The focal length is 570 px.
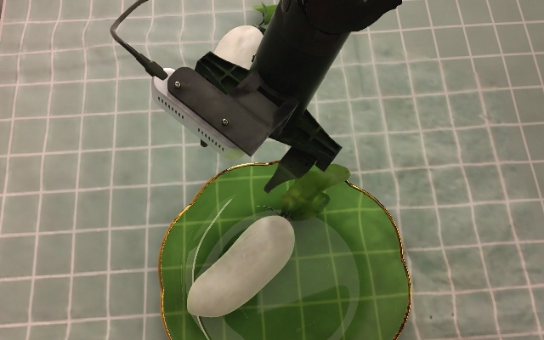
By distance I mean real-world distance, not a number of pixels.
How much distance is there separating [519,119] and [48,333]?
570mm

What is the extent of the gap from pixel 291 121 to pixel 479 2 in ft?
1.348

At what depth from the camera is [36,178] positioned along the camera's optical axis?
2.105 ft

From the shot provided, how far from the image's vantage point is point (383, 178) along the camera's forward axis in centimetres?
64.4

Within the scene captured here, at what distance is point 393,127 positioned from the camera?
67.1 centimetres

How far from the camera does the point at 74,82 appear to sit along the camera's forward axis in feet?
2.275

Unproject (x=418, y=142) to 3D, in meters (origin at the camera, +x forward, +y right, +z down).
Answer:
(0.663, 0.169, -0.032)

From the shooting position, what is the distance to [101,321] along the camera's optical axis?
0.577m

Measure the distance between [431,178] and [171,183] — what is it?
0.291m

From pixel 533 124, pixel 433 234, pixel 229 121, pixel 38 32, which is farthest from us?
pixel 38 32

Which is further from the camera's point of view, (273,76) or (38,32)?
(38,32)

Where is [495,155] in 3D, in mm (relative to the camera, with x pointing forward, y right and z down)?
(657, 255, -17)

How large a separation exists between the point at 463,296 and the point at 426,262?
0.050 m

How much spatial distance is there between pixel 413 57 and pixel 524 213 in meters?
0.228

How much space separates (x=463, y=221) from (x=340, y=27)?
323 mm

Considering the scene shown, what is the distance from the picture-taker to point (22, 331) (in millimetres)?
572

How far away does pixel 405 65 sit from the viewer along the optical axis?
2.318ft

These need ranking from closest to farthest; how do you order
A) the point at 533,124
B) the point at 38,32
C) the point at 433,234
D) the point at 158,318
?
1. the point at 158,318
2. the point at 433,234
3. the point at 533,124
4. the point at 38,32

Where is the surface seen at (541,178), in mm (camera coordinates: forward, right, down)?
(645, 302, 10)

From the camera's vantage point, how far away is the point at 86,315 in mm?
580

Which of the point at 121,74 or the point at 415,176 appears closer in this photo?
the point at 415,176

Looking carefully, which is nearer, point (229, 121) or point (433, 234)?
point (229, 121)

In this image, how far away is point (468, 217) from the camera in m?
0.626
